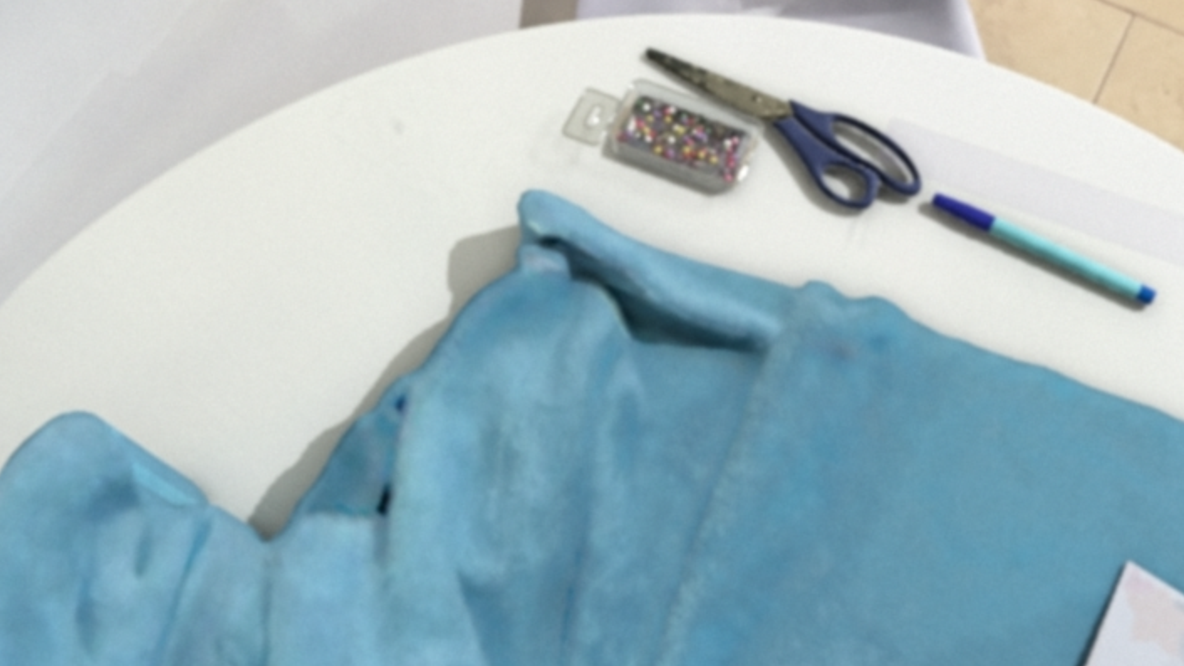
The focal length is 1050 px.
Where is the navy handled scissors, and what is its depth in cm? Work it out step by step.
Position in the image: (814, 130)
Endpoints: (667, 71), (917, 196)
Apparent size = √((917 − 667)² + (196 − 71)²) = 280 px
Actual size ≈ 18.2 cm
Distance from the camera = focal length × actual size ÷ apparent size = 1050 × 18.2 ÷ 280 = 68.2 cm
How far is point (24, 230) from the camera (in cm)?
59.8
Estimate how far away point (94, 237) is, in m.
0.630
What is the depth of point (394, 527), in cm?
49.3
